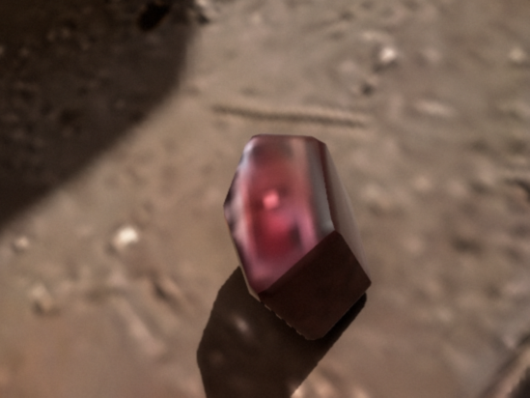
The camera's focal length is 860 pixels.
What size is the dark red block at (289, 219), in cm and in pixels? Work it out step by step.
Real span ≈ 5.9 cm
Endpoints: (261, 133), (327, 331)
Span in pixels = sqrt((327 - 261)^2 + (331 - 133)^2) = 209 px
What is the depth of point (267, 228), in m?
0.221
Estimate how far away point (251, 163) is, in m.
0.233
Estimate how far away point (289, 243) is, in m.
0.217
